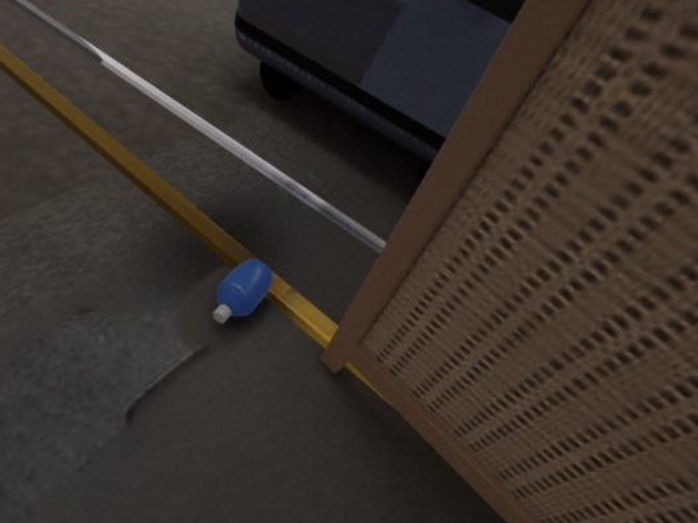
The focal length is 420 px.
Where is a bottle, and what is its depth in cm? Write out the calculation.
Position in the image: (237, 289)
Edge pixels: (216, 319), (265, 264)
Size in pixels = √((265 − 216)² + (319 − 264)²) = 74 px
Actual size ≈ 11.6 cm
Depth = focal length × actual size ÷ size in pixels = 420 × 11.6 ÷ 74 = 65.8 cm
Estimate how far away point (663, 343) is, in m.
0.317
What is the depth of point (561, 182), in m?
0.320
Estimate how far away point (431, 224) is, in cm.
40.4
